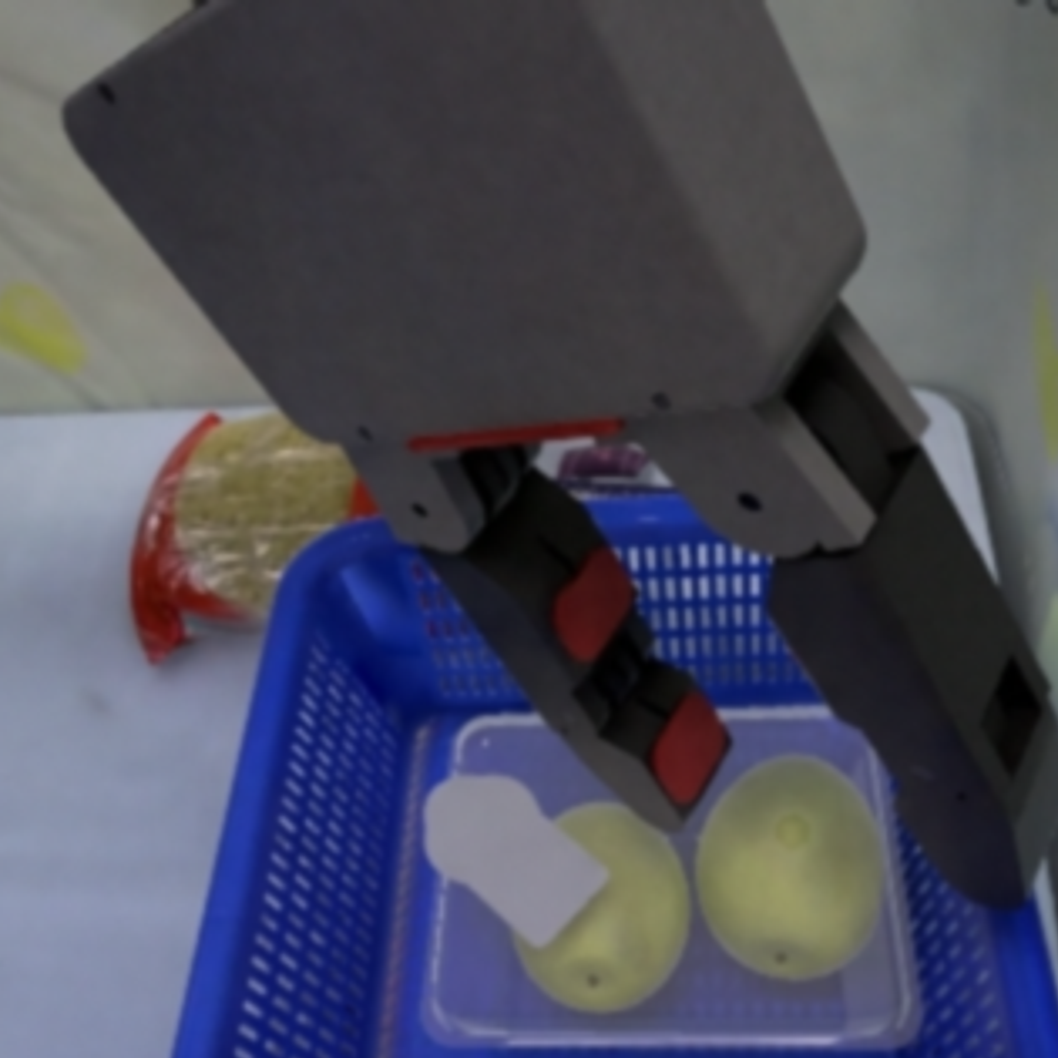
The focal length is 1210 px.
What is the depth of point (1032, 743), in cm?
31.6
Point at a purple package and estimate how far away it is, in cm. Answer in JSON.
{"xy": [579, 465], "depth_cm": 66.0}
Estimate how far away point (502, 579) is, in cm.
36.3
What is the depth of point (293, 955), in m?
0.432
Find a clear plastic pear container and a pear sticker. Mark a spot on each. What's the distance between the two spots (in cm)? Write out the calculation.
Clear plastic pear container: at (717, 898), depth ≈ 41.9 cm
Pear sticker: at (468, 817), depth ≈ 44.4 cm
Offset across the image ≈ 9.1 cm
Depth offset = 44.4 - 41.9 = 2.5 cm
Distance = sqrt(offset across the image^2 + depth offset^2) = sqrt(9.1^2 + 2.5^2) = 9.4 cm
